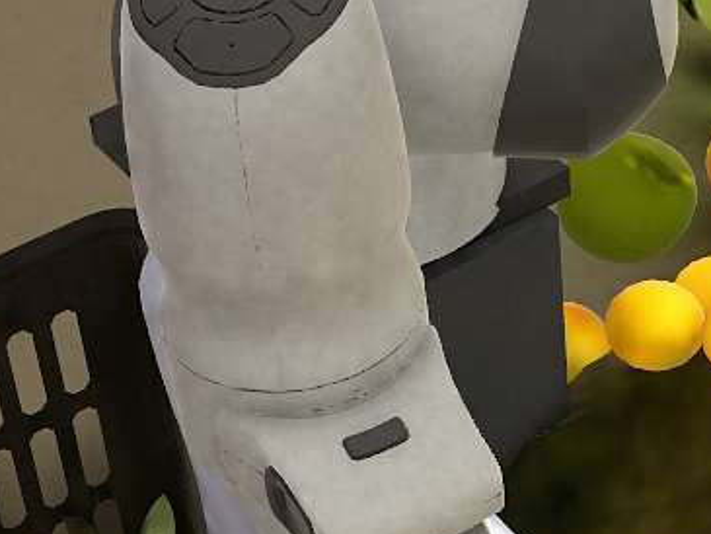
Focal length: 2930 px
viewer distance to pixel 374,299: 0.93 meters
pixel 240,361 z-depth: 0.93 meters
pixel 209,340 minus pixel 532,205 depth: -0.57 meters
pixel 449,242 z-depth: 1.46 meters
